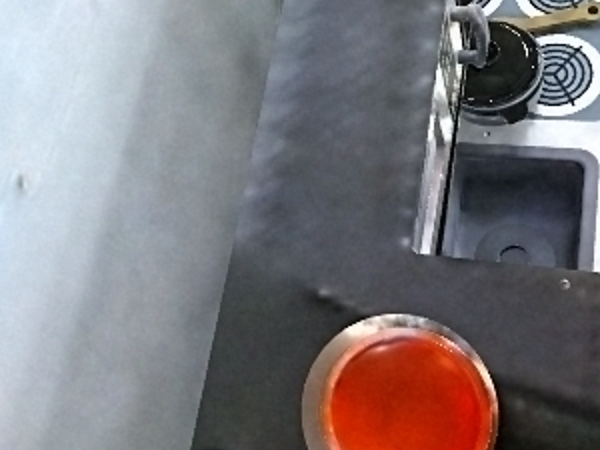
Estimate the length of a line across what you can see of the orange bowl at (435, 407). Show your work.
True size ≈ 11.2 cm
Edges: (322, 415), (492, 415)
Apparent size = 492 - 322 = 170 px
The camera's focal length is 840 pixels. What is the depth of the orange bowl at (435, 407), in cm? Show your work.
Depth = focal length * true size / apparent size = 840 * 11.2 / 170 = 55.3 cm
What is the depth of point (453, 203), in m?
1.068
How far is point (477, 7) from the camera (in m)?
0.763
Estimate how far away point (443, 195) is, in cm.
82.6
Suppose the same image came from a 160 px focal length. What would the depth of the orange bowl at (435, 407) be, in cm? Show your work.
Depth = focal length * true size / apparent size = 160 * 11.2 / 170 = 10.5 cm
